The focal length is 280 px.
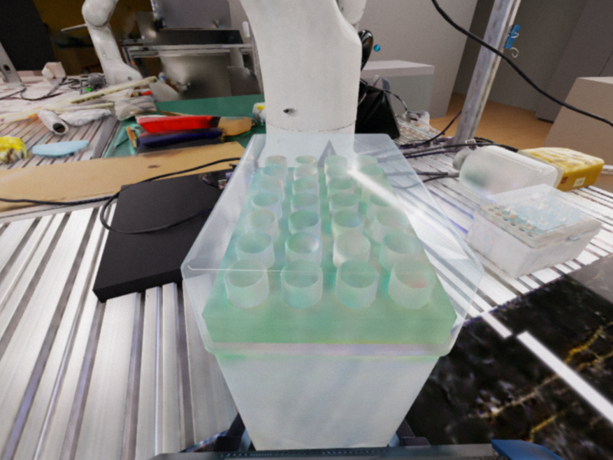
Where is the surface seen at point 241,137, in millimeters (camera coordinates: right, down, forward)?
(-206, -293, 892)

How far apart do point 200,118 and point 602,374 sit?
0.93 metres

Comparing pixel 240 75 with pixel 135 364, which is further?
pixel 240 75

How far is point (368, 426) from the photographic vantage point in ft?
0.45

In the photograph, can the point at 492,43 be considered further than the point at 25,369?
Yes

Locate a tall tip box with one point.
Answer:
(294, 317)

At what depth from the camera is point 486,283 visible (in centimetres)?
32.6

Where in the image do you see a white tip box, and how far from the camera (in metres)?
[516,224], 0.313 metres

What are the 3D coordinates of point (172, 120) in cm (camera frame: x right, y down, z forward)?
(-39.1, -32.0, 82.9)

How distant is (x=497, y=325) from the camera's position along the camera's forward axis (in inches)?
10.91

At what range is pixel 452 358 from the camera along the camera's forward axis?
0.818ft

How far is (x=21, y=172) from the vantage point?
64.0cm

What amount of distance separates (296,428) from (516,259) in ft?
1.04

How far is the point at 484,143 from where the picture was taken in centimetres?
62.1

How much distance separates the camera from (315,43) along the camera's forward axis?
255 mm

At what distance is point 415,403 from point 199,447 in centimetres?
16.8

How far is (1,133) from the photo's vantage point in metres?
0.95

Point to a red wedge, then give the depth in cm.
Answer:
(197, 122), 82.8 cm

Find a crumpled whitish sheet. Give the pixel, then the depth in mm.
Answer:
(79, 114), 1048 mm

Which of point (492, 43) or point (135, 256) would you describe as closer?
point (135, 256)

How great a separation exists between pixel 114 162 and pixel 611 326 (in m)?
0.91
